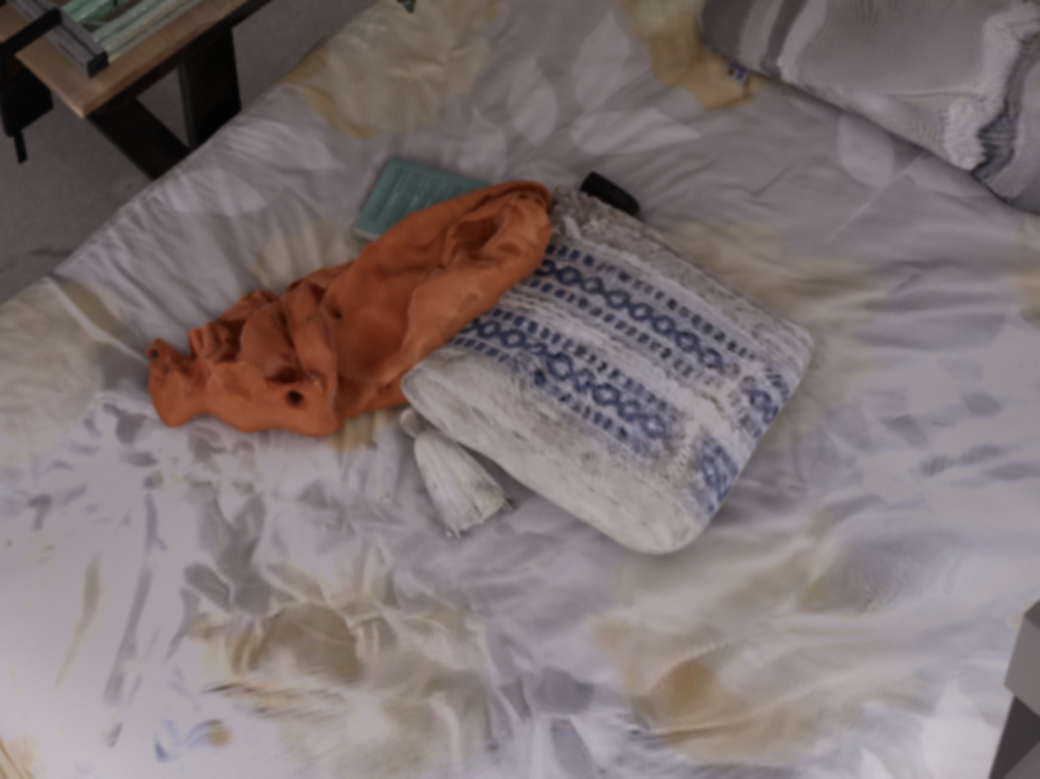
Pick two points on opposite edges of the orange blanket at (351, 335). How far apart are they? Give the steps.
Actual size: about 64.0 cm
Edges: (168, 426), (549, 238)
Size in the image = sqrt((549 - 168)^2 + (426 - 238)^2) = 425 px
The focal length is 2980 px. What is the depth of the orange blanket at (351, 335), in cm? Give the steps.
Distance from the camera = focal length * actual size / size in the image = 2980 * 64.0 / 425 = 448.8 cm
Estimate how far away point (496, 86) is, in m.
4.82
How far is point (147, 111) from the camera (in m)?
5.54
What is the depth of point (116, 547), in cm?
434.2
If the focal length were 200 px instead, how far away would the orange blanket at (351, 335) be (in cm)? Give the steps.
Distance from the camera = focal length * actual size / size in the image = 200 * 64.0 / 425 = 30.1 cm
